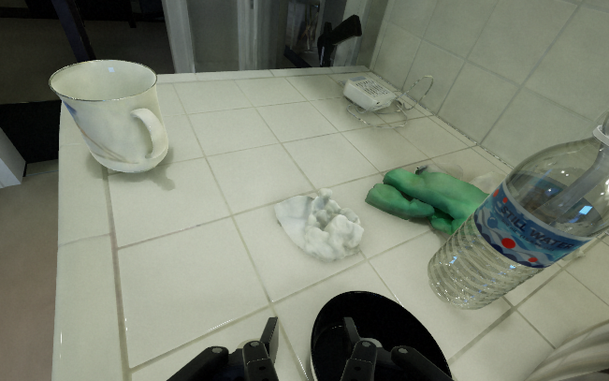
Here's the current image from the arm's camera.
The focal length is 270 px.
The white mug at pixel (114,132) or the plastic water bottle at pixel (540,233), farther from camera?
The white mug

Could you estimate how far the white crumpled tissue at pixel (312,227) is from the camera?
293 mm

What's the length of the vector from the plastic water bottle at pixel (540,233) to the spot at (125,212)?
360 mm

